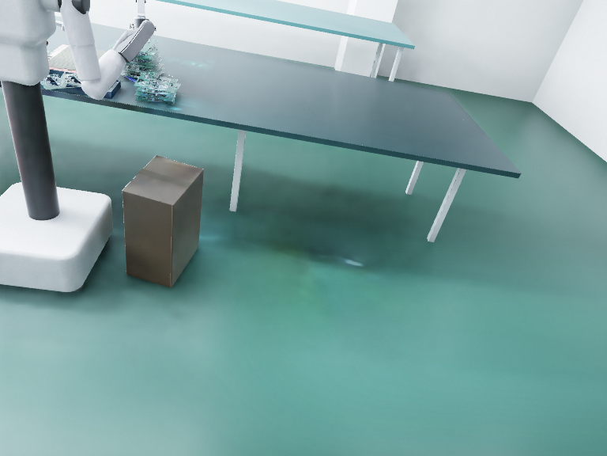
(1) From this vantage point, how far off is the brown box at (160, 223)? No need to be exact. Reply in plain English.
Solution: The camera is separated from the brown box at (160, 223) by 2.0 m.
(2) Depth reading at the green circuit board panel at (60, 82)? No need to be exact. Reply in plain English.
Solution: From the viewpoint of this photo, the green circuit board panel at (60, 82) is 2.0 m away.
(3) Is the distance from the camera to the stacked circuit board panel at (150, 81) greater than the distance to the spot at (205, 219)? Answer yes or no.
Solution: no
